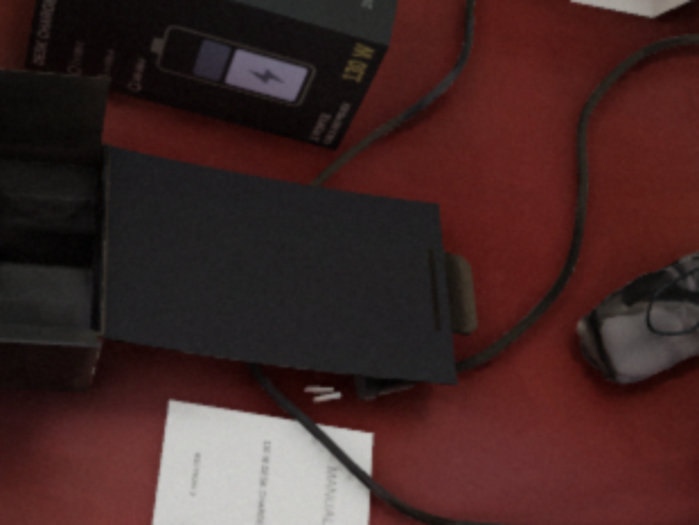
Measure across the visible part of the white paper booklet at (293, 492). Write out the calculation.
Actual size ≈ 10.3 cm
Endpoints: (160, 472), (369, 504)
Apparent size = √((369 − 160)² + (504 − 472)²) = 211 px
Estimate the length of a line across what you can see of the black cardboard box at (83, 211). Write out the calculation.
Actual size ≈ 15.2 cm
Endpoints: (74, 391), (90, 76)
Apparent size = √((90 − 74)² + (391 − 76)²) = 315 px
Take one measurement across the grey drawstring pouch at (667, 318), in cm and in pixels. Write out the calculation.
Actual size ≈ 4.8 cm
Endpoints: (647, 273), (685, 357)
Apparent size = √((685 − 647)² + (357 − 273)²) = 92 px
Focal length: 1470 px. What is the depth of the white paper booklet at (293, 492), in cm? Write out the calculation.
Distance = focal length × actual size / apparent size = 1470 × 10.3 / 211 = 71.8 cm
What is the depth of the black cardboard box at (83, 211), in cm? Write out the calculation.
Distance = focal length × actual size / apparent size = 1470 × 15.2 / 315 = 70.9 cm
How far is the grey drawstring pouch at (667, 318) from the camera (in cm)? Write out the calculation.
Distance = focal length × actual size / apparent size = 1470 × 4.8 / 92 = 76.7 cm
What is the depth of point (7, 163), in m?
0.714
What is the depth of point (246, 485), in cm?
70.6
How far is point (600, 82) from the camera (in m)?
0.876
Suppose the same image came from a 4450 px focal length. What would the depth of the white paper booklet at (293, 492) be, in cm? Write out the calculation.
Distance = focal length × actual size / apparent size = 4450 × 10.3 / 211 = 217.2 cm
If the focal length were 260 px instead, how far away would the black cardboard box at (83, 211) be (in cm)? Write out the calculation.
Distance = focal length × actual size / apparent size = 260 × 15.2 / 315 = 12.5 cm
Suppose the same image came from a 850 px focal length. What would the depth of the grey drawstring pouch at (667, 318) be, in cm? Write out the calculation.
Distance = focal length × actual size / apparent size = 850 × 4.8 / 92 = 44.3 cm
